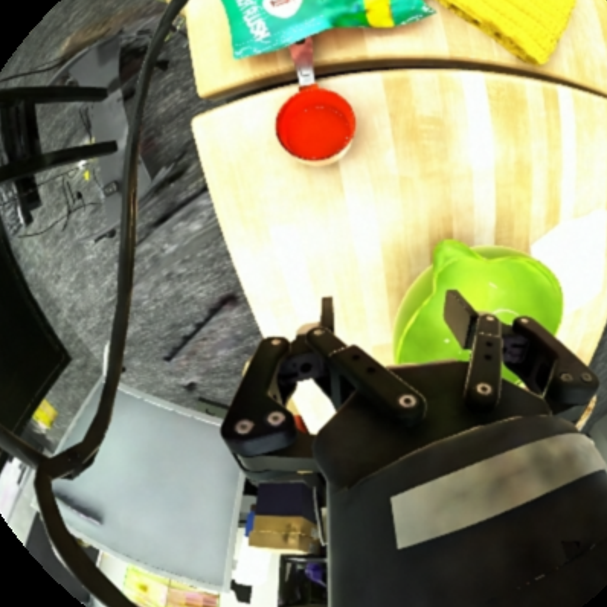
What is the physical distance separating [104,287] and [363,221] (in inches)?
74.19

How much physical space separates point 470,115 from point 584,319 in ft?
1.284

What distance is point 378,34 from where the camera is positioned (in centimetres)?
15.2

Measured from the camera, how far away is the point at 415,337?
0.298 metres

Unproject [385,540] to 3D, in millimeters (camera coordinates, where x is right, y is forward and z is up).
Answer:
(12, 33, -40)

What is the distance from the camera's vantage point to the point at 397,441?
0.224 ft

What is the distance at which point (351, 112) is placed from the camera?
0.168m

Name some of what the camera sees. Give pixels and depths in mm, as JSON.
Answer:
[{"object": "red measuring cup", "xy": [330, 119], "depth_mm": 198}, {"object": "carton", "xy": [285, 540], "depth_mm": 1139}]

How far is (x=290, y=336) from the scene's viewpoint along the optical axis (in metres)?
0.334

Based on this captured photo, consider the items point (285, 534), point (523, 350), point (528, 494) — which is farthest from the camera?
point (285, 534)

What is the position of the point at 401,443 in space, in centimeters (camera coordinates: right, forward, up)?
(2.7, 6.7, -4.0)

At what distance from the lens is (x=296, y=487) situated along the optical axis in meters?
1.425

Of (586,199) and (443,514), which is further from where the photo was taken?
(586,199)

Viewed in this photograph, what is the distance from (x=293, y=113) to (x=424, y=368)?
0.219 metres

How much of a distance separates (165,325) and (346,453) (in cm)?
180.9

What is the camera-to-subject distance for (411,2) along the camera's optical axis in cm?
11.4

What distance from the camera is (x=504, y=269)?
24.0 cm

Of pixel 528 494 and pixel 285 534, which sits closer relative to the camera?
pixel 528 494
